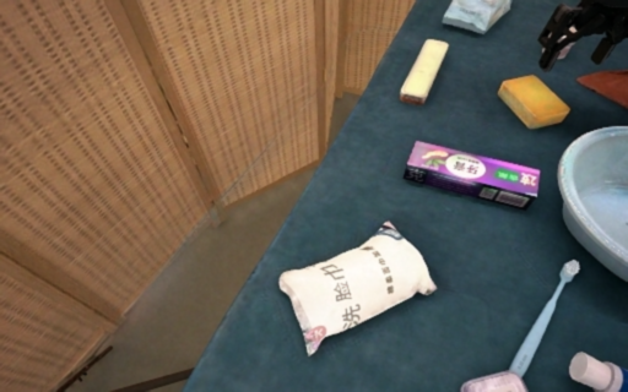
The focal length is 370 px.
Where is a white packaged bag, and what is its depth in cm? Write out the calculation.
Pixel: (369, 267)
Opposite edges: (295, 314), (419, 253)
Apparent span = √((419 - 295)² + (314 - 253)²) = 138 px
True span ≈ 17.9 cm
Depth = focal length × true span / apparent span = 370 × 17.9 / 138 = 48.0 cm
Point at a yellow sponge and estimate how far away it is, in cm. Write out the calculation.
Pixel: (539, 96)
Opposite edges: (510, 79), (554, 123)
Apparent span = √((554 - 510)² + (123 - 79)²) = 62 px
True span ≈ 11.4 cm
Depth = focal length × true span / apparent span = 370 × 11.4 / 62 = 68.0 cm
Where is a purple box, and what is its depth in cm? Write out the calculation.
Pixel: (523, 179)
Opposite edges: (467, 195), (477, 155)
Apparent span = √((477 - 467)² + (195 - 155)²) = 41 px
True span ≈ 6.5 cm
Depth = focal length × true span / apparent span = 370 × 6.5 / 41 = 58.7 cm
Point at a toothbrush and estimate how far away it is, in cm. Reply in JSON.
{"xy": [526, 354], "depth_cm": 43.3}
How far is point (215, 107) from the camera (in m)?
1.094
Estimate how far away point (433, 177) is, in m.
0.573
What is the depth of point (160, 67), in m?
0.920
